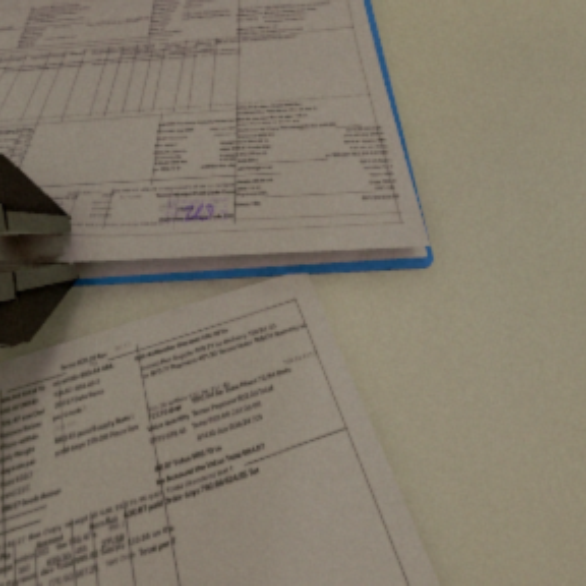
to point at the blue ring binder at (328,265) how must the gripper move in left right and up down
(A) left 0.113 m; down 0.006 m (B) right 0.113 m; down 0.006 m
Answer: B
